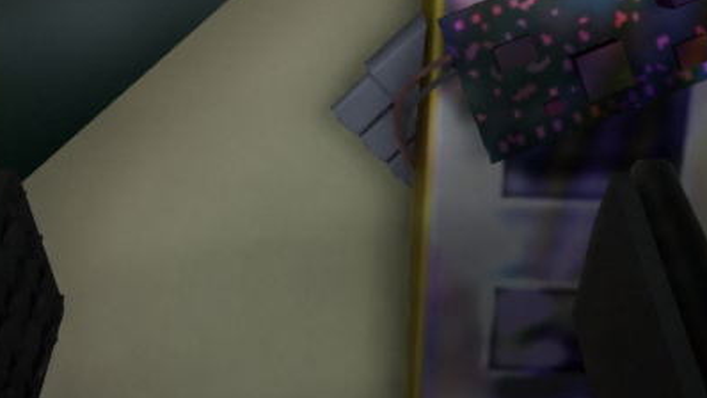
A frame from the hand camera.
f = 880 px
- In this picture, how far from the camera is the point at (421,68)?
a) 27.9 centimeters b) 14.1 centimeters c) 7.2 centimeters
- b) 14.1 centimeters
- In this picture, how far from the camera is the point at (539,381)?
a) 15.3 centimeters b) 29.2 centimeters
- a) 15.3 centimeters
- In this picture, how far from the camera is the point at (178,164)?
a) 9.6 centimeters b) 6.1 centimeters c) 15.3 centimeters
- c) 15.3 centimeters
- In this picture, how far from the camera is the point at (473,13)?
a) 20.9 centimeters b) 13.0 centimeters c) 8.1 centimeters
- b) 13.0 centimeters
- In this picture, how far from the camera is the point at (565,164)?
a) 23.5 centimeters b) 8.7 centimeters c) 14.3 centimeters d) 38.4 centimeters
- c) 14.3 centimeters
- In this picture, how far from the camera is the point at (608,338)?
a) 4.7 centimeters b) 9.5 centimeters
- b) 9.5 centimeters
- I want to know how far the point at (524,233) is from the camera.
a) 14.6 centimeters b) 21.2 centimeters
- a) 14.6 centimeters
